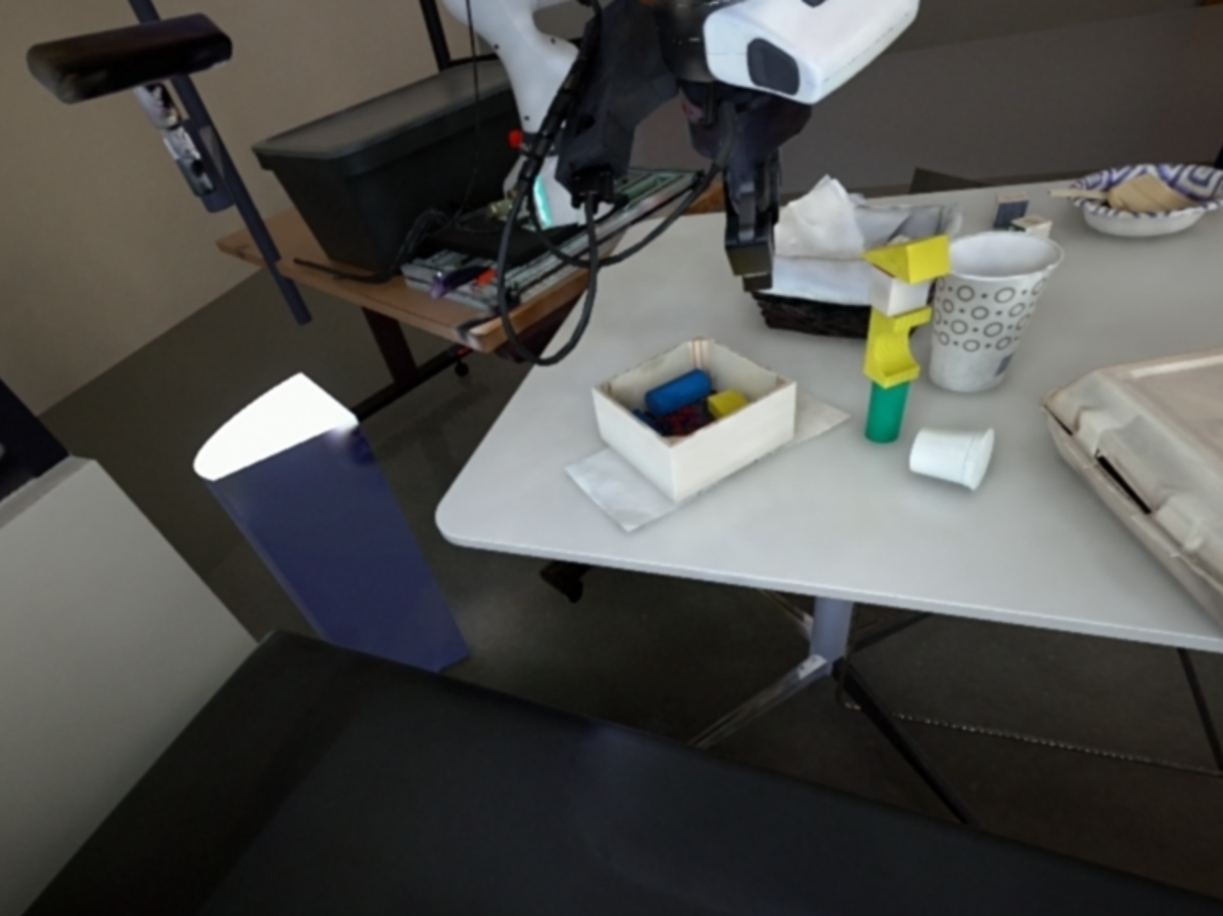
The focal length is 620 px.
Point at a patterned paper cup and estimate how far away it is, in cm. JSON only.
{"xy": [964, 320], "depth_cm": 52.6}
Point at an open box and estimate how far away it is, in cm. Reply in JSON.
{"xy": [678, 462], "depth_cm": 51.7}
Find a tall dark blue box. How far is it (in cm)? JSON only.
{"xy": [331, 495], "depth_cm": 100.4}
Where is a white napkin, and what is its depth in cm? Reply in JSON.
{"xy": [626, 499], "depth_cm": 56.3}
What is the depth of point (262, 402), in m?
1.04
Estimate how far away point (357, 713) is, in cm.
76.9
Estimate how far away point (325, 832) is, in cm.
66.5
